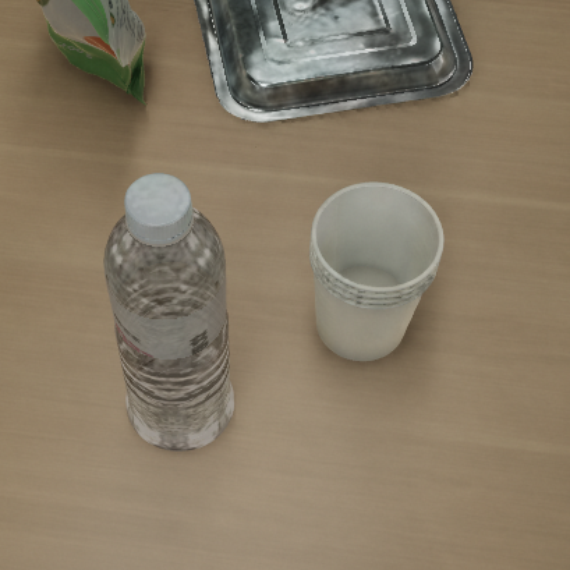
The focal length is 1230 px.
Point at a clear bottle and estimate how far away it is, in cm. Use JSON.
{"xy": [190, 403], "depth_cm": 67.8}
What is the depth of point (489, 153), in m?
0.845
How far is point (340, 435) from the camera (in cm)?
73.6
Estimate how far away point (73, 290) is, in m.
0.793
